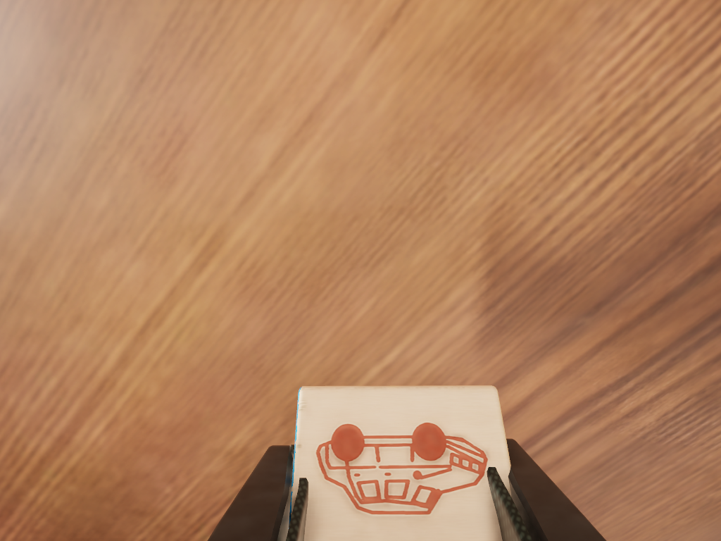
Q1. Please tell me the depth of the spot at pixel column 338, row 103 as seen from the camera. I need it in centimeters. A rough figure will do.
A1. About 13 cm

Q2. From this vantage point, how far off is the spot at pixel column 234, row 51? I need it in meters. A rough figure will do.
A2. About 0.12 m

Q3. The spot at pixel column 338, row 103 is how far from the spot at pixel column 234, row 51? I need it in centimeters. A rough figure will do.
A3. About 2 cm

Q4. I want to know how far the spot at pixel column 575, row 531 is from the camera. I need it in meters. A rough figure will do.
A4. About 0.09 m

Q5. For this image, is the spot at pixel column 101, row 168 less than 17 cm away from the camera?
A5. Yep

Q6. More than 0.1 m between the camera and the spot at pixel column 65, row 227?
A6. Yep

